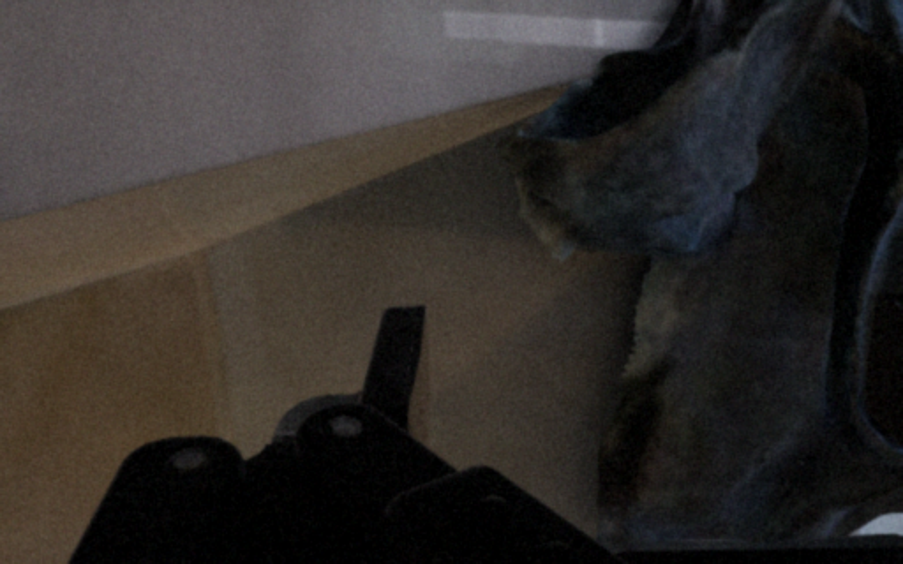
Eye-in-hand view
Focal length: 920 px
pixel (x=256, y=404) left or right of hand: Left.
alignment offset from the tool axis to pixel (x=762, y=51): Right by 0.047 meters, up by 0.035 meters.
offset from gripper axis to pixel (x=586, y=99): Left by 0.001 meters, up by 0.025 meters.
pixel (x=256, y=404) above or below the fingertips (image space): Below.
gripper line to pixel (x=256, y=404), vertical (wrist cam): Down by 0.092 meters.
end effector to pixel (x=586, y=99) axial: 0.083 meters.
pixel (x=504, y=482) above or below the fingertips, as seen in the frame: Below.
